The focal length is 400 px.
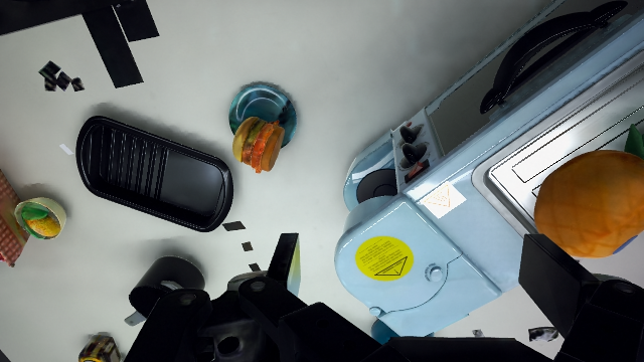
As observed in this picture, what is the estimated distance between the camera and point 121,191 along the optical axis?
0.688 metres

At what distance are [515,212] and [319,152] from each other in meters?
0.304

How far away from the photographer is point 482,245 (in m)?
0.436

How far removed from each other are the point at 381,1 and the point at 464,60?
13.5 cm

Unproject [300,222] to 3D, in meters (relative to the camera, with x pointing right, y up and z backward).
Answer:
(-0.037, -0.072, -0.697)

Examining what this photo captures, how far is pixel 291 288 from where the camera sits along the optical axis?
0.132 metres

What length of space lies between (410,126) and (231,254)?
0.415 metres

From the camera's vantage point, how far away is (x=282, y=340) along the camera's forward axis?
95 mm

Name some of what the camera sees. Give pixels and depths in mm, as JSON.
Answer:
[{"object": "pale bowl", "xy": [49, 203], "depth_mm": 703}, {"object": "light blue breakfast station", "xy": [424, 208], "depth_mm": 421}, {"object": "toy hamburger", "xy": [259, 138], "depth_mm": 549}, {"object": "black ridged grill pan", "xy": [145, 167], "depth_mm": 673}]

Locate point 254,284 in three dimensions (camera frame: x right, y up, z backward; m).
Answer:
(-0.019, -0.029, -0.114)

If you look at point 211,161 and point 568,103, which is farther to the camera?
point 211,161

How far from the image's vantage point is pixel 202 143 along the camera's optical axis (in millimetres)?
642

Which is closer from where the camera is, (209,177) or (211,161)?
(211,161)

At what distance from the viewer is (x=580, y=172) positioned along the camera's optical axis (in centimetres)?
34.7

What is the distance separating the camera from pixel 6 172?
28.06 inches

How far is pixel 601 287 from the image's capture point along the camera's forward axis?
0.110 metres

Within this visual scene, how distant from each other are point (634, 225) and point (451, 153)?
0.158 m

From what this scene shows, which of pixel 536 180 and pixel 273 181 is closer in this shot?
pixel 536 180
